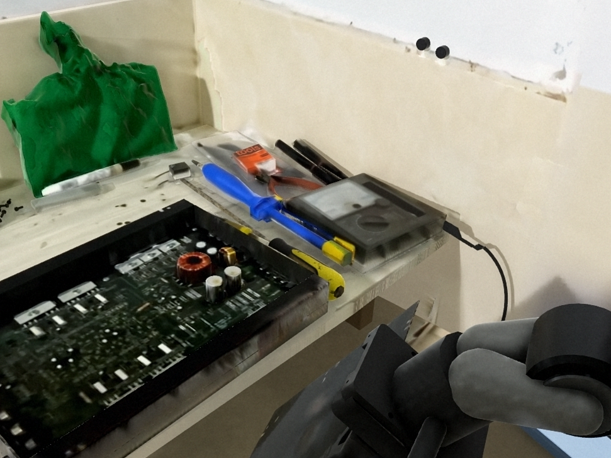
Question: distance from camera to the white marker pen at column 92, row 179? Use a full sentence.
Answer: Relative to the camera, the white marker pen at column 92, row 179 sits at a depth of 91.9 centimetres.

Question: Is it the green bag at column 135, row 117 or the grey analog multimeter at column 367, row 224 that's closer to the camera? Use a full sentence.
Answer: Between the green bag at column 135, row 117 and the grey analog multimeter at column 367, row 224, the lens is nearest to the grey analog multimeter.

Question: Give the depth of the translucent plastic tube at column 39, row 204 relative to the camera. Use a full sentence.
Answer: The translucent plastic tube at column 39, row 204 appears at a camera distance of 85.9 centimetres.

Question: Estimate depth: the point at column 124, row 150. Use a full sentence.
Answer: The estimated depth of the point at column 124, row 150 from the camera is 95.9 centimetres.

